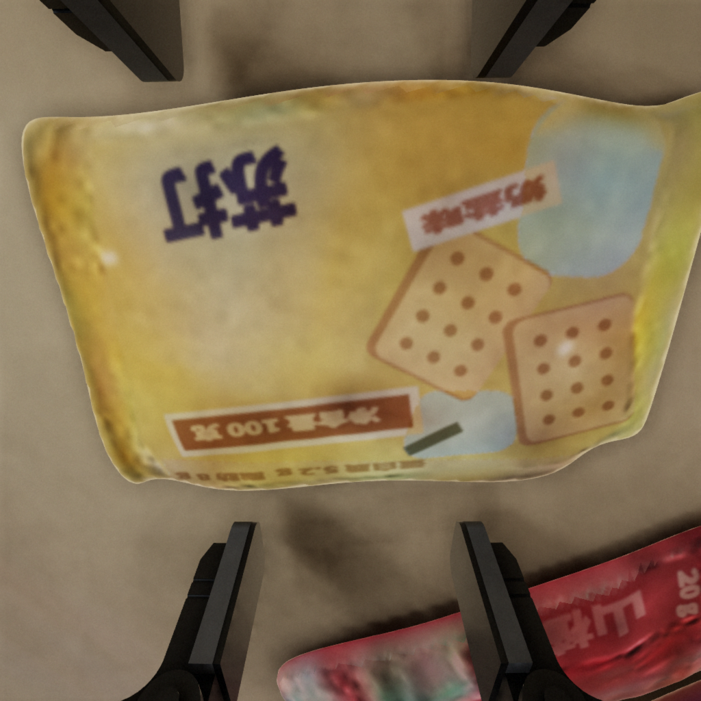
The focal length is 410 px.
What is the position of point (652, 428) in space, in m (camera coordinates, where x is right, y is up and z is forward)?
(0.093, -0.024, 0.125)

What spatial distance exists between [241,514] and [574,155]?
0.135m

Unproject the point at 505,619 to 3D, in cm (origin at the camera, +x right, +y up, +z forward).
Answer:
(3.5, -6.1, 9.1)

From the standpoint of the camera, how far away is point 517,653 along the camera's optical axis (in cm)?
8.5

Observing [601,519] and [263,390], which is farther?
[601,519]

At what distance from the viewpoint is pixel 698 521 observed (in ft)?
0.451

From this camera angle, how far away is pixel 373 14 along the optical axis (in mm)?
90

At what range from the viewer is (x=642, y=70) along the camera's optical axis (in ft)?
0.307

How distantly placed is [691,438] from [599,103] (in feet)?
0.345

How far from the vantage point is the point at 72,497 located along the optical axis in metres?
0.133

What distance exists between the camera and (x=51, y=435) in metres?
0.125

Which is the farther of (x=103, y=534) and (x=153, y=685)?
(x=103, y=534)

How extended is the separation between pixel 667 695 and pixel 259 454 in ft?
0.592

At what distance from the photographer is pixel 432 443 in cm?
10.2

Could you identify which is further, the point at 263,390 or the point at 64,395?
the point at 64,395

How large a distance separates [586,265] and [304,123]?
0.216ft

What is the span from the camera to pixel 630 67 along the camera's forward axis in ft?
0.307
